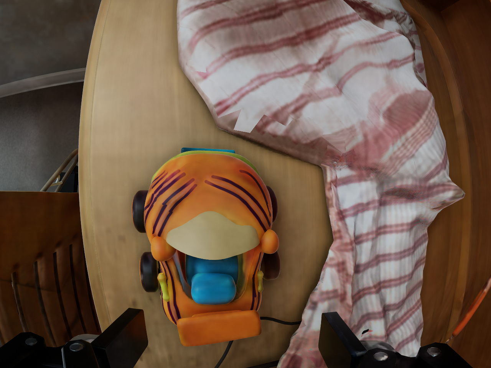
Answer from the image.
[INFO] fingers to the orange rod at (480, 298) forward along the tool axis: 78 millimetres.
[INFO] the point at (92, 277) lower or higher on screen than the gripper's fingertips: Higher.
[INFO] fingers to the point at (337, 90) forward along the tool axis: 58 millimetres.
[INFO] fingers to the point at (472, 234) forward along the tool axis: 143 millimetres.
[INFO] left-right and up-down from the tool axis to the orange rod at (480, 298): 299 millimetres to the right / 69 millimetres down.
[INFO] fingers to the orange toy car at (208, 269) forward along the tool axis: 28 millimetres.
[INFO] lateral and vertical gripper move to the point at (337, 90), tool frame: 79 millimetres to the right / 145 millimetres up.
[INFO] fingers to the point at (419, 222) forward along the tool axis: 102 millimetres.
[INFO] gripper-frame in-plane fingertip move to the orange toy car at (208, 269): 15 millimetres to the left / 20 millimetres up.
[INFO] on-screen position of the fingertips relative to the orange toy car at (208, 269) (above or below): Below.
